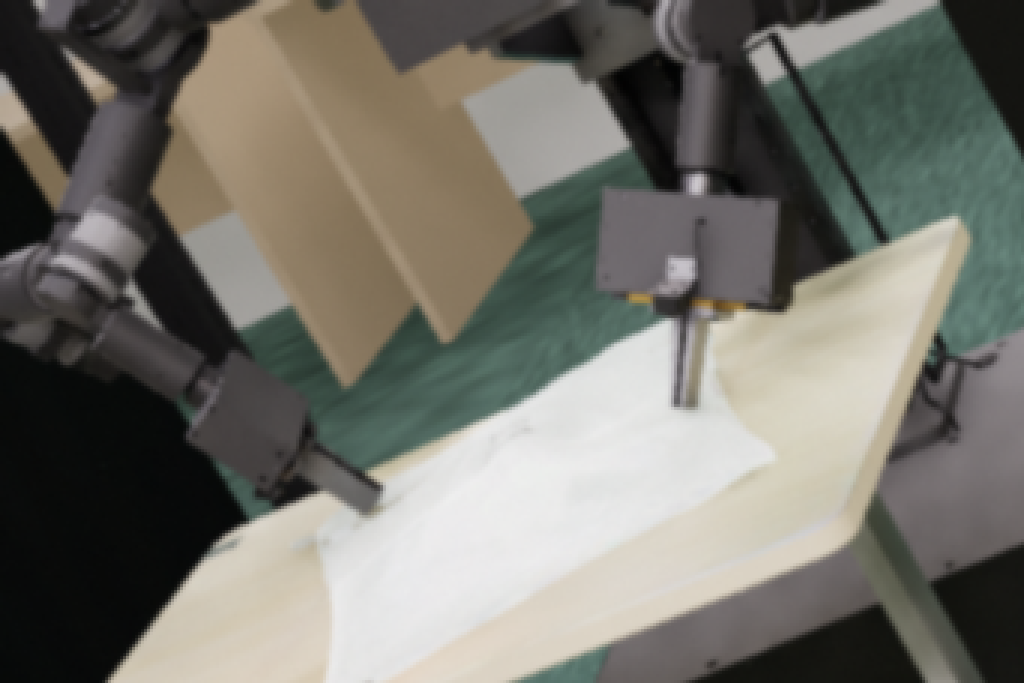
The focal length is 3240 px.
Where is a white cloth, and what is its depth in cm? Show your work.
Position in the image: (588, 444)
Edges: (332, 607), (721, 388)
Apparent span = √((721 - 332)² + (607 - 388)²) = 446 px
True span ≈ 35.9 cm
Depth = focal length · true span / apparent span = 3240 · 35.9 / 446 = 260.8 cm
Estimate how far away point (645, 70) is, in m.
3.212
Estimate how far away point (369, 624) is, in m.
2.509
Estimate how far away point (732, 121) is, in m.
2.575
